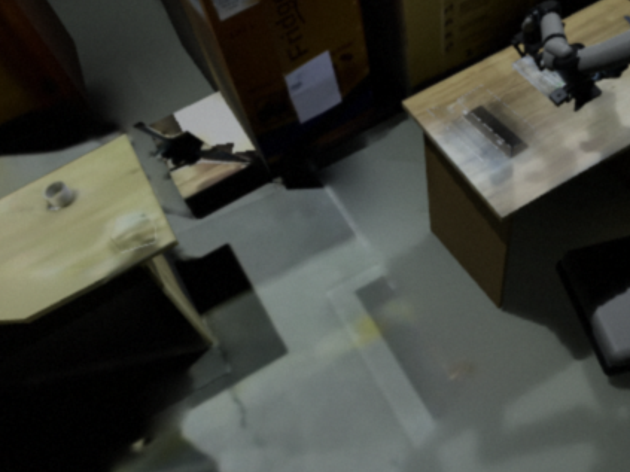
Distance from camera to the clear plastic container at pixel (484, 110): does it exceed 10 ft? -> No
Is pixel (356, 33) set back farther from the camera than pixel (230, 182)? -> No
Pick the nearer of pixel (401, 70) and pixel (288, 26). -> Pixel (288, 26)
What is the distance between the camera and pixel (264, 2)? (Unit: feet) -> Approx. 7.4 ft
